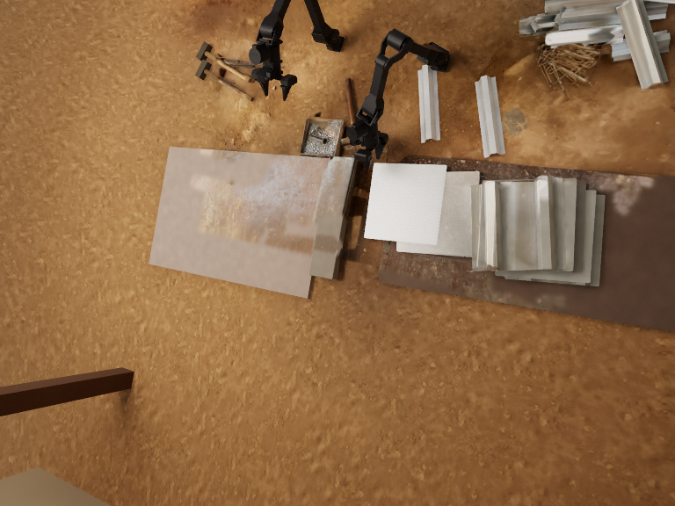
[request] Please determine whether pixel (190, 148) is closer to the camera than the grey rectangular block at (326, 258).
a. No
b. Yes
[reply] a.
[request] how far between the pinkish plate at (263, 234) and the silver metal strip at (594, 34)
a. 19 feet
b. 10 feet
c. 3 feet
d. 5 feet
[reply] d.
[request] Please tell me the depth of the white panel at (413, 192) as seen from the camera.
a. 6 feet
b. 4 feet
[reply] a.
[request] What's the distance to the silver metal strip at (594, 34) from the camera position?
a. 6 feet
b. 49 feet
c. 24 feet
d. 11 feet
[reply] a.
